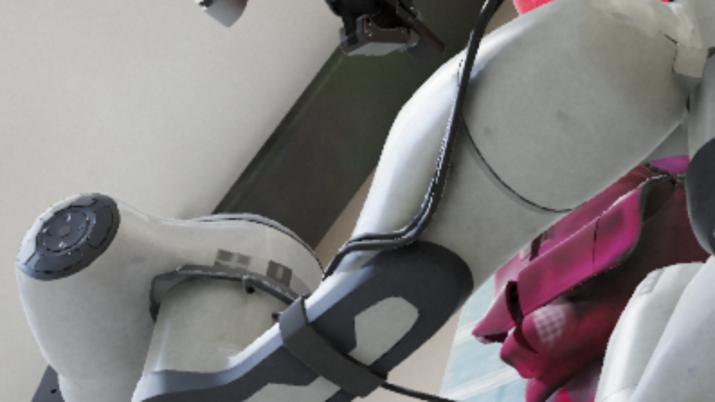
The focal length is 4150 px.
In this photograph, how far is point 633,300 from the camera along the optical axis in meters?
2.60

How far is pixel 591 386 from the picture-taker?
3294 millimetres

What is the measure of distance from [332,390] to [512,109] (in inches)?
8.45

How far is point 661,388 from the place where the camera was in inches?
96.77

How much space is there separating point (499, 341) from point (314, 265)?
89.3cm

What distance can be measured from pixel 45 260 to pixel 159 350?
3.53 inches

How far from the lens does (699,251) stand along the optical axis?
3.30 meters

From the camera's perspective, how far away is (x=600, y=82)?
2.26m

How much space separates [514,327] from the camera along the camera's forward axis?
3.32m

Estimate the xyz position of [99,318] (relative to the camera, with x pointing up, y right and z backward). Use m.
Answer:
(-0.070, -0.154, -2.487)

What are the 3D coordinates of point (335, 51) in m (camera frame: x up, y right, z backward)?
(0.173, -0.025, -4.809)

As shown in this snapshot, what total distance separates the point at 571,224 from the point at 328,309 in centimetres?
103.1

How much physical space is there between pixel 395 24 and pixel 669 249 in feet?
0.92

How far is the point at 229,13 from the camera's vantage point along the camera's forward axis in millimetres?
3246

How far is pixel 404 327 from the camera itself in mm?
2359

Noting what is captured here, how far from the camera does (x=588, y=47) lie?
2265 millimetres

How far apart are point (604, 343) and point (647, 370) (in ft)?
2.73

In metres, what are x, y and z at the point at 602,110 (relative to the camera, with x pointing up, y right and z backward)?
(0.049, 0.134, -2.269)
